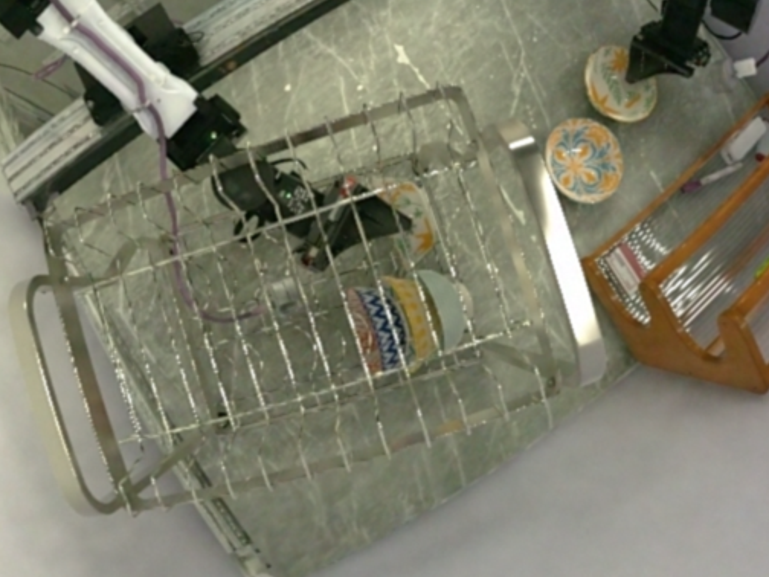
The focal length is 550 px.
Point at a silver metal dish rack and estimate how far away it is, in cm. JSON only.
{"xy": [574, 287], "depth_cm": 32.7}
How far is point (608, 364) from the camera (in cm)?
70.9
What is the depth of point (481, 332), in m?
0.732
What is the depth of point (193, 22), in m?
0.819
